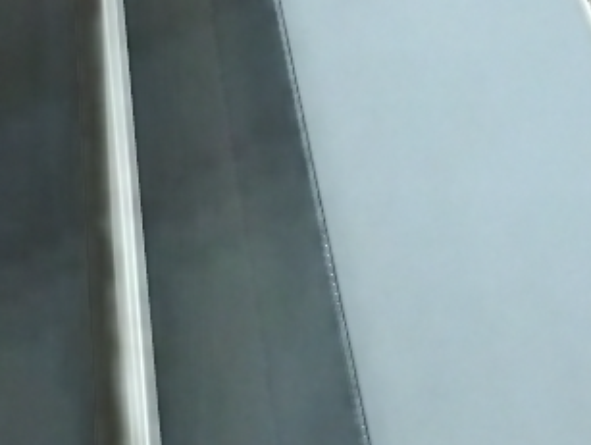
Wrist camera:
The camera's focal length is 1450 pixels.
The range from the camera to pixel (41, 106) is 40.2 cm.
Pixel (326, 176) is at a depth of 33.5 cm.
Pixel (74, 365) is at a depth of 33.4 cm.
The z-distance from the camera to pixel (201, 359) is 31.7 cm.
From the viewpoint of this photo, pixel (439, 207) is 31.2 cm away.
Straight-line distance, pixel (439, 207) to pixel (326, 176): 3.4 cm.
